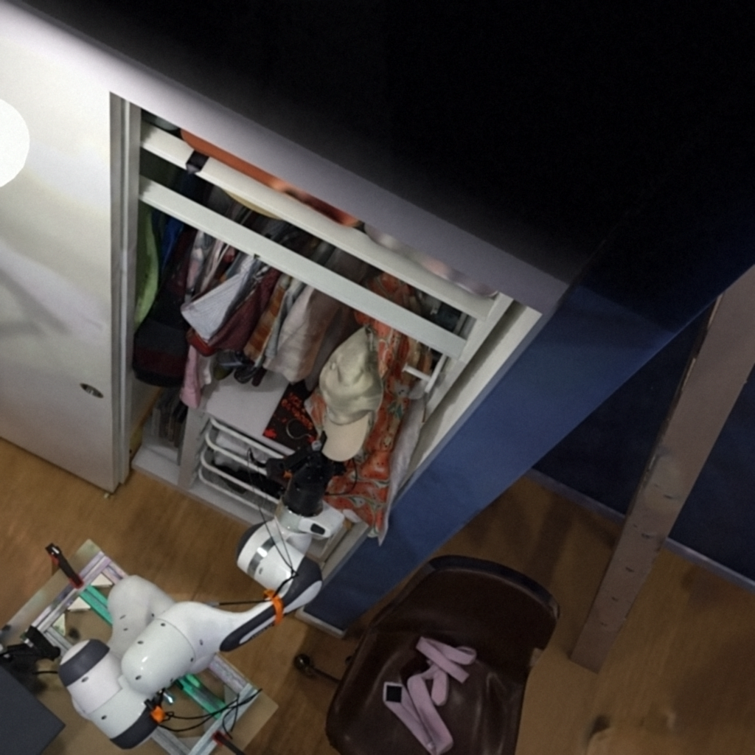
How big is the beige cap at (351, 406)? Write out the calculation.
Physical span ~ 22.2 cm
Edge pixels: (349, 338), (354, 455)
Span in the image = sqrt((354 - 349)**2 + (455 - 338)**2) = 117 px
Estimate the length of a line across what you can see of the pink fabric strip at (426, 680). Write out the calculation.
Physical span ~ 25.9 cm
Edge pixels: (413, 733), (437, 640)
Span in the image = sqrt((437 - 413)**2 + (733 - 640)**2) = 96 px
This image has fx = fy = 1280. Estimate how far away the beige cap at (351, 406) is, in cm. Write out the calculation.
Depth = focal length * physical span / span in the image = 1280 * 22.2 / 117 = 242.9 cm
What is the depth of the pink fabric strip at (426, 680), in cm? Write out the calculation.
Depth = focal length * physical span / span in the image = 1280 * 25.9 / 96 = 345.3 cm
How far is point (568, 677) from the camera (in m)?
4.058
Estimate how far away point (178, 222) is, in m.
2.570
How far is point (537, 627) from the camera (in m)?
3.314
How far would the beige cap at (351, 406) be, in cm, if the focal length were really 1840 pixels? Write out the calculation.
Depth = focal length * physical span / span in the image = 1840 * 22.2 / 117 = 349.1 cm
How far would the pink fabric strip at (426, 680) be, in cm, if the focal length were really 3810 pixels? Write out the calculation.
Depth = focal length * physical span / span in the image = 3810 * 25.9 / 96 = 1027.9 cm
